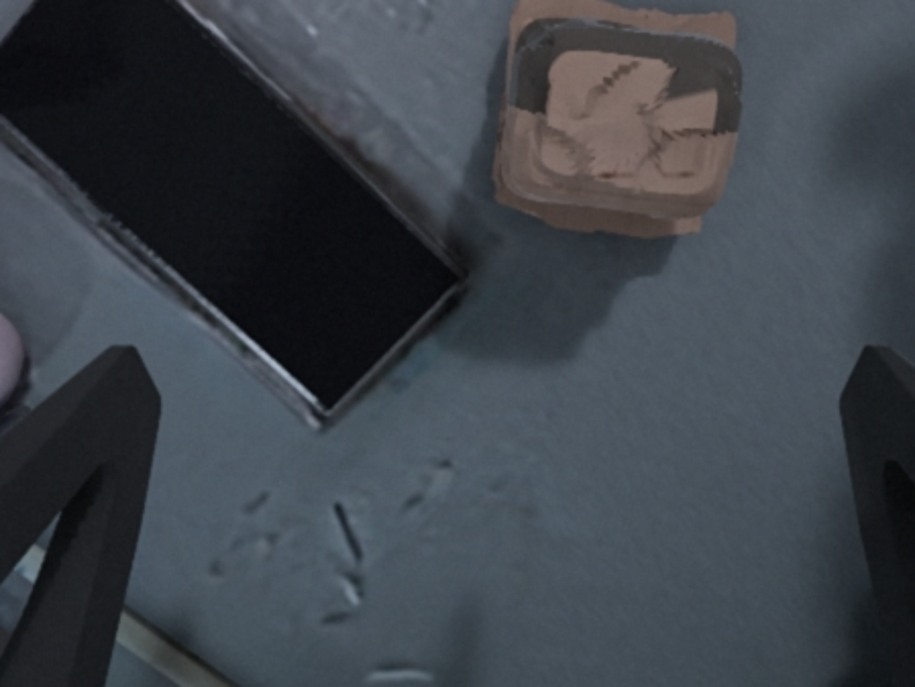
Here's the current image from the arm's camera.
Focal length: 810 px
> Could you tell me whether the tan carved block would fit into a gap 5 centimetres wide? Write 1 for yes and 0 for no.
0
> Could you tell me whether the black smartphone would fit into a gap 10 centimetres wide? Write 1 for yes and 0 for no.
1
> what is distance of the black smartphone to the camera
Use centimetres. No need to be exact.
Close to 27 centimetres.
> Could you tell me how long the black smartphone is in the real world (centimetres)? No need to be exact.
Estimated 17 centimetres.
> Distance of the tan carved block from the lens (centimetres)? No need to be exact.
Around 19 centimetres.
